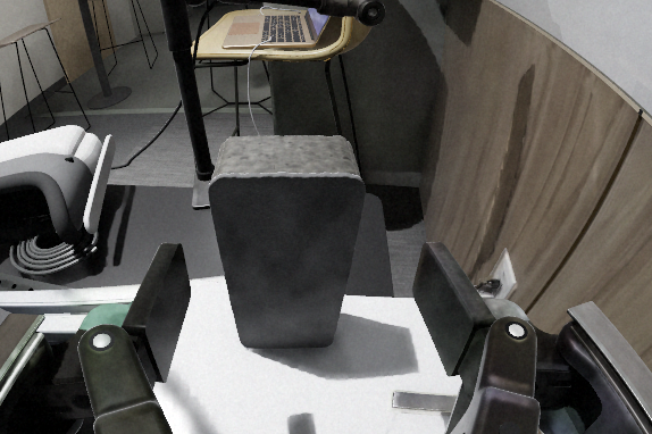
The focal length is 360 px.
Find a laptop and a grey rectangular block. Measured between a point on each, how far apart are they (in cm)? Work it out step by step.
Laptop: at (241, 34), depth: about 83.5 cm
Grey rectangular block: at (292, 274), depth: about 14.5 cm
Offset across the image: about 41.7 cm
Depth offset = 83.5 - 14.5 = 69.0 cm
Total distance = sqrt(offset across the image^2 + depth offset^2) = sqrt(41.7^2 + 69.0^2) = 80.6 cm
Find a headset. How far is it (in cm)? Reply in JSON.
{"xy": [72, 195], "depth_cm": 30.2}
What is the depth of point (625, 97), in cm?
25.9
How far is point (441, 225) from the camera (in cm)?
108.3
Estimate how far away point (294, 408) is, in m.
0.17
